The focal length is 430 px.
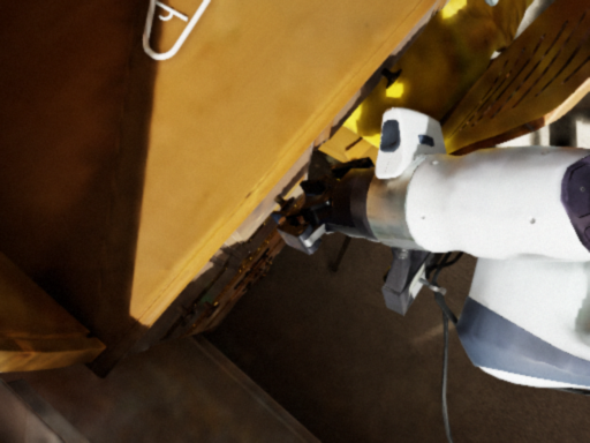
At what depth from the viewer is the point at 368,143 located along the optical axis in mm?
800

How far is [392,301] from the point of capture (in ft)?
1.433

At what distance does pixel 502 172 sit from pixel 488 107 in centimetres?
40.2

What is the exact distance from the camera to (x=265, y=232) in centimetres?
71.8

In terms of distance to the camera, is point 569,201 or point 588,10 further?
point 588,10

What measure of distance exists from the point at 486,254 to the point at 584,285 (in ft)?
0.292

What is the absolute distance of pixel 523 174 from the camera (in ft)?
0.938

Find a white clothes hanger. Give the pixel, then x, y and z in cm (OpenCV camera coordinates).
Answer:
(146,50), at (-16.2, -18.7, 46.6)

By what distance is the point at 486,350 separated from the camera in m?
0.347

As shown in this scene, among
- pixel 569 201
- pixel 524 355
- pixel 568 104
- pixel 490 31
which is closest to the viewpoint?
pixel 569 201

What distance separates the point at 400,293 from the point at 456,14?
567 mm

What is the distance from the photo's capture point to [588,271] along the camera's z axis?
1.120 ft

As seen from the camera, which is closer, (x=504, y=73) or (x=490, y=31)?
(x=504, y=73)

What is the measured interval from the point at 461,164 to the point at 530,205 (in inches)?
2.57

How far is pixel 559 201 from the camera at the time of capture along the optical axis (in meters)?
0.269

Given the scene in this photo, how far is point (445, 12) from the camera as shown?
0.735 metres

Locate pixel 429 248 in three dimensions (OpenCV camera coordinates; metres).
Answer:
(0.116, 0.023, 0.369)

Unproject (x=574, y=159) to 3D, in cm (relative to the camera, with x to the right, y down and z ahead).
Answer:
(18.1, -4.0, 27.6)
